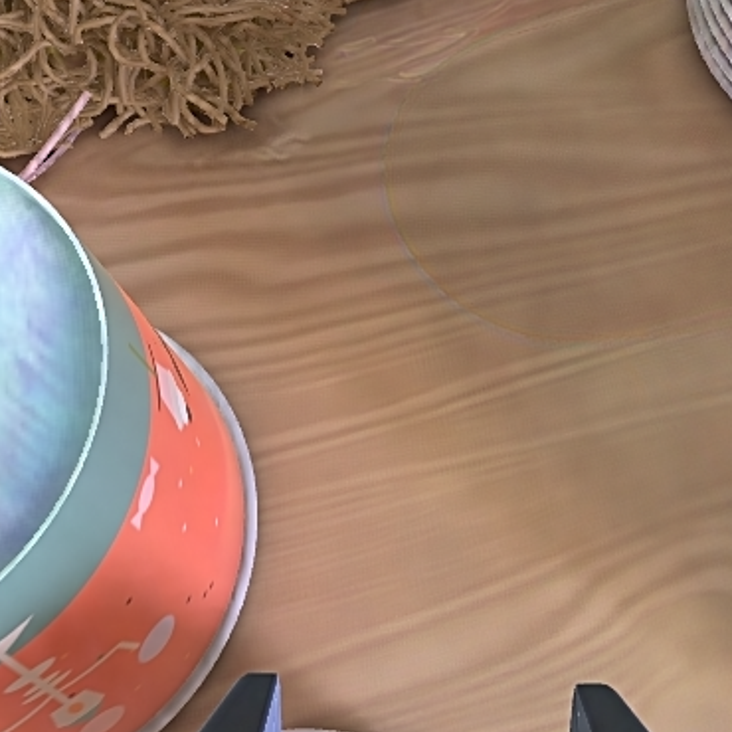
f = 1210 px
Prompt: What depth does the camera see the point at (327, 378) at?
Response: 0.415 m

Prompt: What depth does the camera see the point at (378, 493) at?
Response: 0.400 m

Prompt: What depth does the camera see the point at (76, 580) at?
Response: 0.283 m

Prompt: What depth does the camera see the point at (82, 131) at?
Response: 0.455 m

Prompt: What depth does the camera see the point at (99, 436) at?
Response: 0.269 m

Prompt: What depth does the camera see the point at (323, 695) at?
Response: 0.378 m

